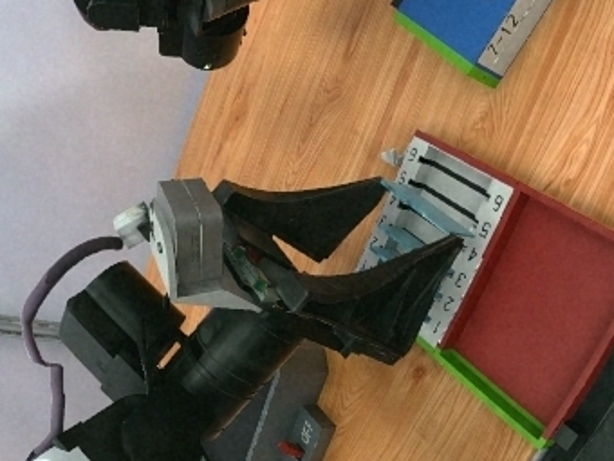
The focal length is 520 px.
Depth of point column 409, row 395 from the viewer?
40.3 centimetres
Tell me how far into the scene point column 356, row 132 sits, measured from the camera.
49.1 centimetres
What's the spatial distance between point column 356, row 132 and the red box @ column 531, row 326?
25.5 centimetres
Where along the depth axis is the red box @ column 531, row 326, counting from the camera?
31.7 centimetres
